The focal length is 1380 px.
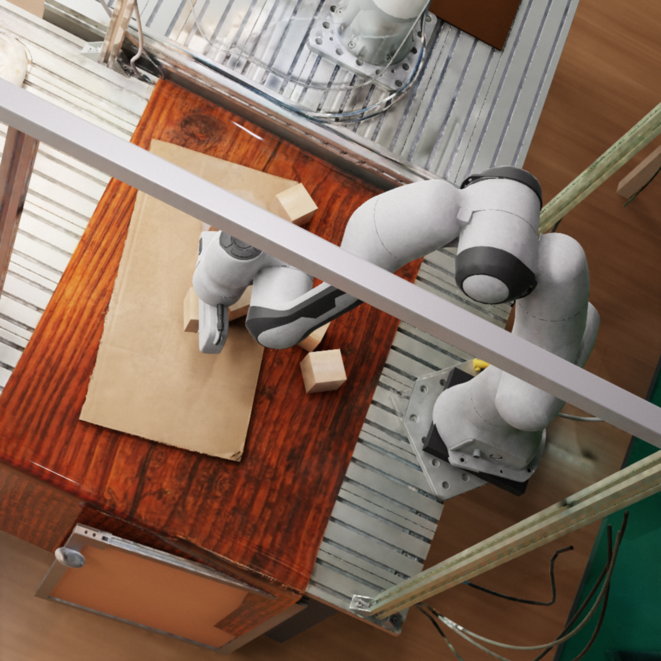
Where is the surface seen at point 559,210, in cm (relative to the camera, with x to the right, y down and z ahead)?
(42.0, -22.0, 252.6)

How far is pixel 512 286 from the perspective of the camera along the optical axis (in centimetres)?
194.1

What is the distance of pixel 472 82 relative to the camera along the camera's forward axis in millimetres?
2793

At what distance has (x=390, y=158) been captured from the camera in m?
2.665

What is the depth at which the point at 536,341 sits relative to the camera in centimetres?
211.5

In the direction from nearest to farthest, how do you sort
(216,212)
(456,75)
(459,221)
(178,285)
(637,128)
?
(216,212), (459,221), (637,128), (178,285), (456,75)

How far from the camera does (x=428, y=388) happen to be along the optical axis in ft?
8.453

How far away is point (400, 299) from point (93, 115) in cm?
134.3

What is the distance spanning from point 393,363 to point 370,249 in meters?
0.590

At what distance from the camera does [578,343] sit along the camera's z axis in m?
2.138

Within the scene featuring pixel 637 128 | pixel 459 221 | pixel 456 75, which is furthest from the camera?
pixel 456 75

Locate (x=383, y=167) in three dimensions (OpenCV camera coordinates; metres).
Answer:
(0.101, -0.314, 2.658)

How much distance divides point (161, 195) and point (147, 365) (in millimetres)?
1068

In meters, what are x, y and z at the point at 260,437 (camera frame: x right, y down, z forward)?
(-0.125, 0.191, 2.454)

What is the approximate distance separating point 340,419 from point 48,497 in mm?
539

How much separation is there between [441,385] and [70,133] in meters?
1.343

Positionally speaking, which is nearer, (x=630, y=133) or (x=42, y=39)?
(x=630, y=133)

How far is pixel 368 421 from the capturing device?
2545mm

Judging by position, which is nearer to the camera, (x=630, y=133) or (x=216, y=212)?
(x=216, y=212)

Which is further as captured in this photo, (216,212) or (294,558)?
(294,558)

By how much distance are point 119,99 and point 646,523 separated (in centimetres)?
129.3

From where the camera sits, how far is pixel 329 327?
8.449 ft

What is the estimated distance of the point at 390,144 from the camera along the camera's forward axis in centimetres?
267.6
